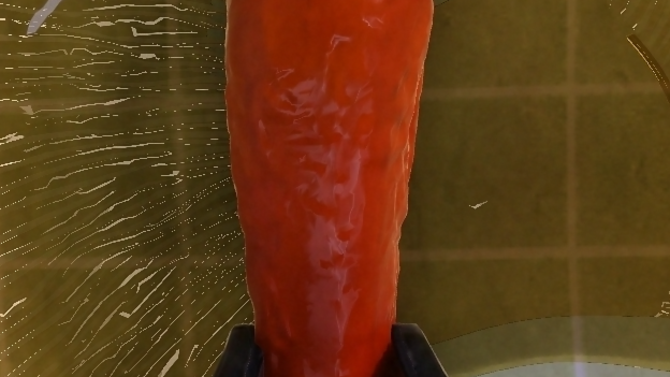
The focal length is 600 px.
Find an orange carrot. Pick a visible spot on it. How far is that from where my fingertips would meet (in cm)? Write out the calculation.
Where the fingertips would meet: at (326, 355), depth ~ 12.6 cm
Orange carrot: at (323, 141), depth ~ 10.0 cm
Forward = object depth - fingertip depth = 10.0 - 12.6 = -2.6 cm
Right of the fingertips ~ -0.2 cm
Down from the fingertips ~ -4.4 cm
Total distance = sqrt(forward**2 + right**2 + down**2) = sqrt((-2.6)**2 + (-0.2)**2 + (-4.4)**2) = 5.1 cm
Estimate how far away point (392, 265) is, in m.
0.113
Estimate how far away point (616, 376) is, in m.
0.144
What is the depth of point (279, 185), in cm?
10.5
